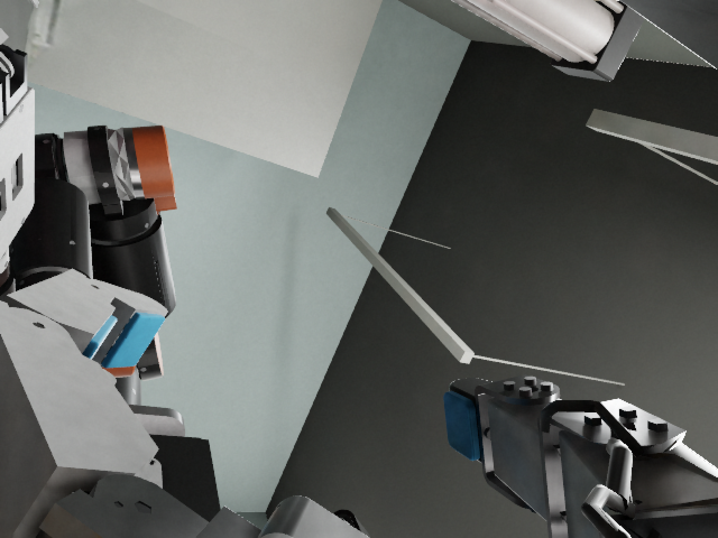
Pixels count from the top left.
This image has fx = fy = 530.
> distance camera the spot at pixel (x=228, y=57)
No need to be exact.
161 centimeters
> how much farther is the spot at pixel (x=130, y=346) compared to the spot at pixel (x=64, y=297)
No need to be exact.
4 centimeters
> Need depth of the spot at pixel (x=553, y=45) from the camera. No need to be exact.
49 centimeters
